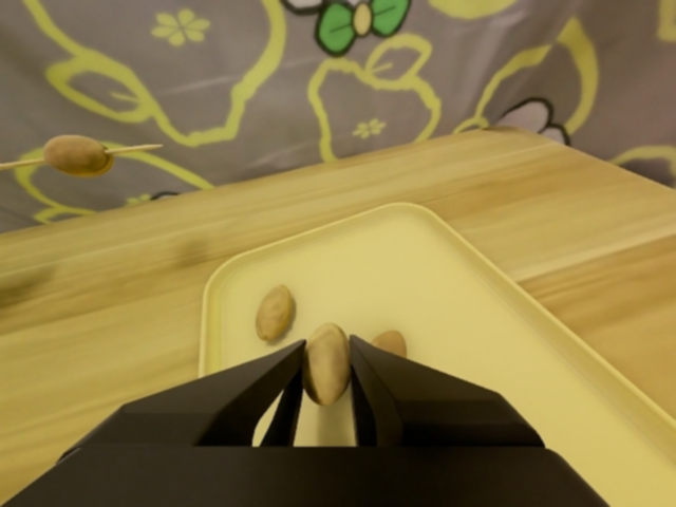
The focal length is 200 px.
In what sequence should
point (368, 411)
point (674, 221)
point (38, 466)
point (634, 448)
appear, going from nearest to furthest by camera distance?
1. point (368, 411)
2. point (634, 448)
3. point (38, 466)
4. point (674, 221)

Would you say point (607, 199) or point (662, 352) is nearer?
point (662, 352)

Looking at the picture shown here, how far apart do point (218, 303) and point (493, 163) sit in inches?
14.23

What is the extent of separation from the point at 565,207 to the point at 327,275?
0.822 feet

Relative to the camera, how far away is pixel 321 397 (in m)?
0.085

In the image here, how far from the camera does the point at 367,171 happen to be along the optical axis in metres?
0.291

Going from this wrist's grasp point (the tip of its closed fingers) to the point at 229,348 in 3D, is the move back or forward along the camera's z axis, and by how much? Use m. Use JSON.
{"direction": "forward", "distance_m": 0.044}

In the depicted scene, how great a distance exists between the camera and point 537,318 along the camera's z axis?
13.4 cm

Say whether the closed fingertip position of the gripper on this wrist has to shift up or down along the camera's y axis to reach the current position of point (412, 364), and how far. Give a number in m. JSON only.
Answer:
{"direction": "up", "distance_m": 0.022}

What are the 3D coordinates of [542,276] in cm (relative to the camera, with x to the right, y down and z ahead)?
(16.3, 1.8, 16.3)

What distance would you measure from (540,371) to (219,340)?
21.0 cm

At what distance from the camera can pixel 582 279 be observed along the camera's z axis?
15.8cm

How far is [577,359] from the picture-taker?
0.391ft

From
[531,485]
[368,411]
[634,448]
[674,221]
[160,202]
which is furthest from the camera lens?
[160,202]

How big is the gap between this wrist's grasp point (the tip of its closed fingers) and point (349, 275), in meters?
0.081

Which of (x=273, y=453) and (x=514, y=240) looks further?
(x=514, y=240)

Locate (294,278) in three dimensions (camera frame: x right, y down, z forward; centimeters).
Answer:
(-3.9, 2.2, 18.2)

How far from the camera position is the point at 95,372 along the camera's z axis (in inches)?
5.91

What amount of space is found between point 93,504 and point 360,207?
0.784 feet

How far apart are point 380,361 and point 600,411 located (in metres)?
0.150

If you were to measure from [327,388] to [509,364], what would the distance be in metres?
0.117

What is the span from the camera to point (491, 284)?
157 mm

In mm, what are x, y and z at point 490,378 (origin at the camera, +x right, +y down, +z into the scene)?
(91, 75, 122)

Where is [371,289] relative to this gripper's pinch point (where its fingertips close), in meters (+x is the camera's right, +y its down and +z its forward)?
(0.032, -0.019, 0.062)

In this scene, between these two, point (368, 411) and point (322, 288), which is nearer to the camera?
point (368, 411)

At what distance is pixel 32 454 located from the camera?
0.403 ft

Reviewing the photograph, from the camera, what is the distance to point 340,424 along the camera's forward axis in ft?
0.379
